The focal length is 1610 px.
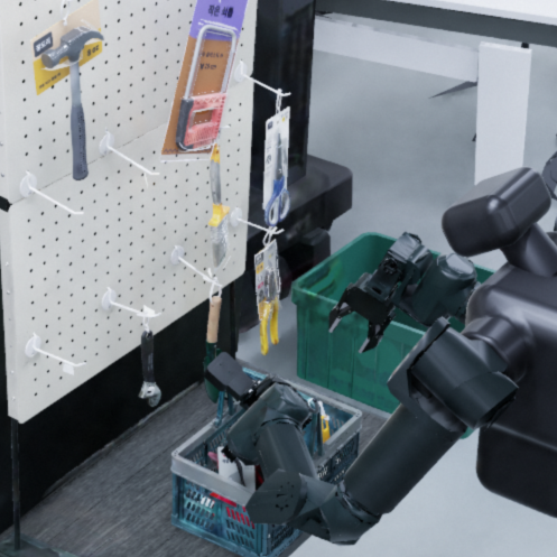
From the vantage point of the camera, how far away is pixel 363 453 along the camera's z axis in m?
2.183

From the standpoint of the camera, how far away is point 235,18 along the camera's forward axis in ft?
8.211

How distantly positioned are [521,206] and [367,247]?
235.5 cm

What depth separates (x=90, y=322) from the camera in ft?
8.583

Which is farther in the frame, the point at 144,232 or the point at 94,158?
the point at 144,232

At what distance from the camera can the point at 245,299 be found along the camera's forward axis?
14.989 ft

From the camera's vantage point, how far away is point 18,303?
8.014 ft

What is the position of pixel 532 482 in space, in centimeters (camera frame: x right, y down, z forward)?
(36.6, 29.4, 232.0)

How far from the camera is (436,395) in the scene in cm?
212.3

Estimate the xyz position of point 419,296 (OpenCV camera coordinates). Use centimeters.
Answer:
(24.1, 3.1, 274.5)

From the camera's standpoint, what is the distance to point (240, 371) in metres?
2.631

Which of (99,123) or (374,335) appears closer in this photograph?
(99,123)

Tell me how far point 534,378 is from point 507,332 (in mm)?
85

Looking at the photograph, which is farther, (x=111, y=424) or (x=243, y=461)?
(x=111, y=424)

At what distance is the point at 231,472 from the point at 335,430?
0.207 meters

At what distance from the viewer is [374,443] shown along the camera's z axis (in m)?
2.169

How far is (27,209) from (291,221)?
2.315 m

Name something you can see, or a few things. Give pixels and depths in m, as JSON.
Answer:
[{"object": "yellow handled pliers", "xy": [272, 279], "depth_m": 2.885}, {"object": "blue handled scissors", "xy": [277, 136], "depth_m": 2.744}, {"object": "hammer", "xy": [65, 38], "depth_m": 2.174}, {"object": "hacksaw", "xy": [197, 80], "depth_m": 2.477}, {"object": "green garden trowel", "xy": [212, 317], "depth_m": 2.757}, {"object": "scraper", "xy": [219, 245], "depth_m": 2.666}]
